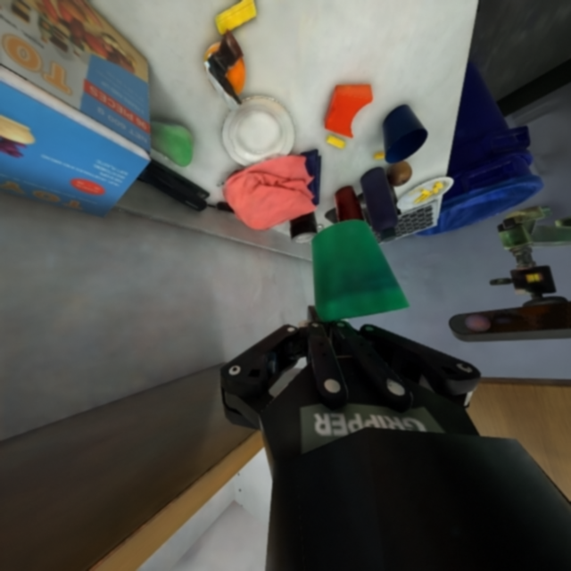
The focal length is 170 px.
| the blue cup at (400, 146) or the green cup at (363, 281) nearer camera | green cup |
| pixel (415, 220) distance from the white plate at (267, 133) (cm) | 91.3 |
| the pink cloth at (288, 180) depth beyond the white plate at (267, 133) (cm) | 10.7 |
| distance pixel (77, 194) to the pink cloth at (288, 180) (cm) | 42.1 |
| nearest to cam (pixel (49, 426)|pixel (328, 305)) | pixel (328, 305) |
| pixel (90, 33) / the blue cup at (400, 146) distance (cm) | 54.2 |
| range to pixel (90, 33) (cm) | 19.8 |
